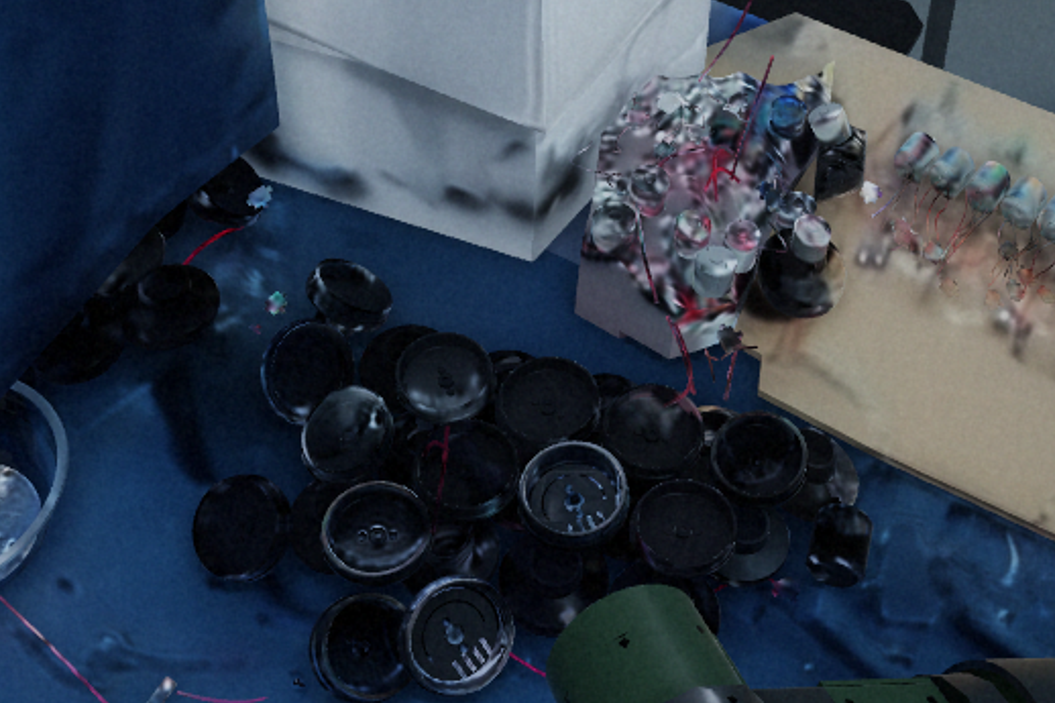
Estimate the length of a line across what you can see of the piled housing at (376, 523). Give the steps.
True span ≈ 5.7 cm
Edge pixels: (376, 481), (376, 586)
Apparent span = 586 - 481 = 105 px
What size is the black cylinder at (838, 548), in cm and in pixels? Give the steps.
True span ≈ 4.6 cm
Edge pixels: (831, 586), (847, 505)
Apparent span = sqrt((847 - 831)^2 + (586 - 505)^2) = 83 px
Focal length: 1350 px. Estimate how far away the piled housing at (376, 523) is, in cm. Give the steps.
Distance = focal length * true span / apparent span = 1350 * 5.7 / 105 = 73.3 cm
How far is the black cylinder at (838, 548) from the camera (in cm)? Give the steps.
Distance = focal length * true span / apparent span = 1350 * 4.6 / 83 = 74.8 cm
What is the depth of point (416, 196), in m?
0.895
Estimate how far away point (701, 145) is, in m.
0.905
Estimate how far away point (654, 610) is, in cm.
41.8
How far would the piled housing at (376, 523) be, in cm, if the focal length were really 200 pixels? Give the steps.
Distance = focal length * true span / apparent span = 200 * 5.7 / 105 = 10.9 cm
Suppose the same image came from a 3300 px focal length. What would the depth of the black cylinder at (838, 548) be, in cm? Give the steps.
Distance = focal length * true span / apparent span = 3300 * 4.6 / 83 = 182.9 cm
